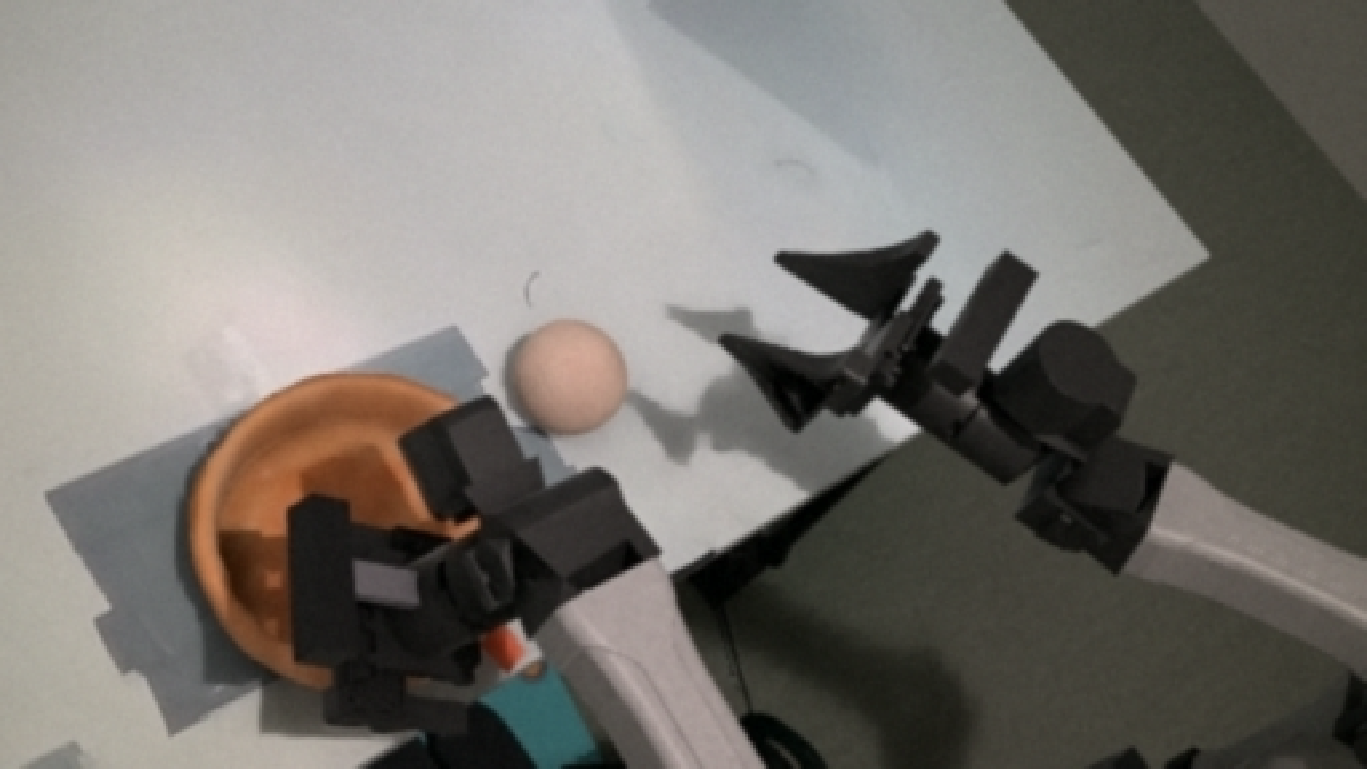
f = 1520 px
open gripper how much for the pale pinkish sphere located at column 578, row 377? 8.6 cm
Tell me the distance from the camera to the pale pinkish sphere located at column 578, row 377. 112.0 cm
